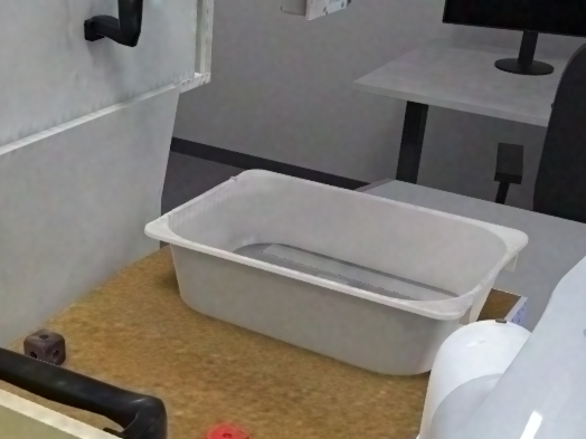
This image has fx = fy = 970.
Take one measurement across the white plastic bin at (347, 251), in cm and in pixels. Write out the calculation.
True size ≈ 41.8 cm
Edge pixels: (144, 228), (481, 309)
Apparent size = sqrt((481 - 144)^2 + (309 - 228)^2) = 347 px
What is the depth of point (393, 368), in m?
1.12
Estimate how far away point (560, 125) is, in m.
2.35
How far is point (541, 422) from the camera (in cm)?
65.6
